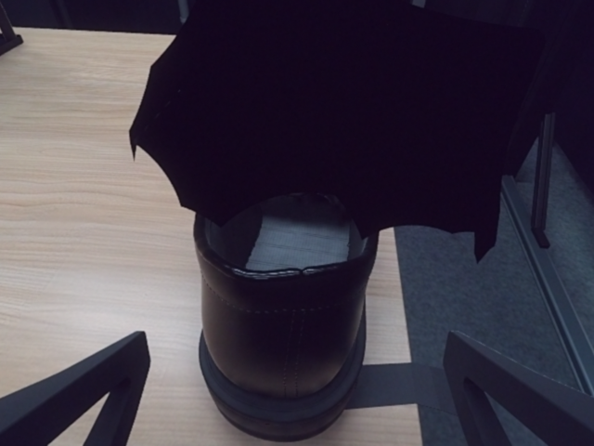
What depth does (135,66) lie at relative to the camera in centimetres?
46.6

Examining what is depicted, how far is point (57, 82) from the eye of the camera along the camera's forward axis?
43.1 cm

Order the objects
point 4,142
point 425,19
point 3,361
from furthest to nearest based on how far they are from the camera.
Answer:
point 4,142
point 3,361
point 425,19

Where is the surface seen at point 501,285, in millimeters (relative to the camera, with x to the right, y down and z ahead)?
(594, 182, 1088)

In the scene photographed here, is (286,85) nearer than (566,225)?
Yes

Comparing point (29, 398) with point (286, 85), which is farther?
point (29, 398)

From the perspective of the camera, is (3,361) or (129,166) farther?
(129,166)

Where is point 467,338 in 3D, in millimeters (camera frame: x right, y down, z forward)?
(51, 35, 113)

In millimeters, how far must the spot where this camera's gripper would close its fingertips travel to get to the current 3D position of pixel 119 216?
205

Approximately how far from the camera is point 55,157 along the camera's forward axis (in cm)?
32.7

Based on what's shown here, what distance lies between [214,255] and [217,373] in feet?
0.216

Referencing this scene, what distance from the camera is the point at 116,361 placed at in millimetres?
102

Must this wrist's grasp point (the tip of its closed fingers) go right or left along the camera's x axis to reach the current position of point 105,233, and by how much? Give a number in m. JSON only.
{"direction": "left", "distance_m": 0.135}

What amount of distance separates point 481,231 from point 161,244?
0.262 metres

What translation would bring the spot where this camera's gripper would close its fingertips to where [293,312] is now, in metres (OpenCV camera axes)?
(-0.001, -0.012, -0.004)

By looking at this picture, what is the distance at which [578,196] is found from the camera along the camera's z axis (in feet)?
4.535

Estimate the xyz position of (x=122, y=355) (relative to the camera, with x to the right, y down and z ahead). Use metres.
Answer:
(-0.049, 0.037, 0.105)

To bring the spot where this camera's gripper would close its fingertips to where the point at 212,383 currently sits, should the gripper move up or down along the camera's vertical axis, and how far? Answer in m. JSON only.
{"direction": "down", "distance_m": 0.027}

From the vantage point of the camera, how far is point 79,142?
0.344 meters

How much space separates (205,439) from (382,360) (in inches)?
3.82

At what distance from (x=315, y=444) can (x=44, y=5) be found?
184.7cm

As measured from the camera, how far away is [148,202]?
0.944ft

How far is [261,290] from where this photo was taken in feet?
0.381

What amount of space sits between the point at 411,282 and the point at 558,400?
3.477ft

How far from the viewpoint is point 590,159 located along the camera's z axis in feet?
4.405

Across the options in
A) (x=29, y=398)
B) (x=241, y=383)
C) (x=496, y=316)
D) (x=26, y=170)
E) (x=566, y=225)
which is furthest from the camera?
(x=566, y=225)
